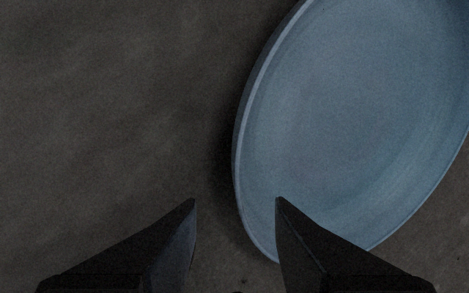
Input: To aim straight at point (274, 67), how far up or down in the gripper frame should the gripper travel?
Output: Should be 37 mm up.
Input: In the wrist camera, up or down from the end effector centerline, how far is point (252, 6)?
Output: Target offset 68 mm up.
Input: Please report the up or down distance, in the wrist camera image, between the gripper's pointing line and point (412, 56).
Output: Just 26 mm up.
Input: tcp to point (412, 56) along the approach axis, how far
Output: Roughly 123 mm ahead of the tips.
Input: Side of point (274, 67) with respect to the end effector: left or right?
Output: Right, no doubt.
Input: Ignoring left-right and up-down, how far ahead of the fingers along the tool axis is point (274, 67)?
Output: Estimated 66 mm.
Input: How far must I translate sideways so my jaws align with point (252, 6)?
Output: Something like 8 mm right.
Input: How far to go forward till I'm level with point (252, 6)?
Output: 64 mm from the fingertips.
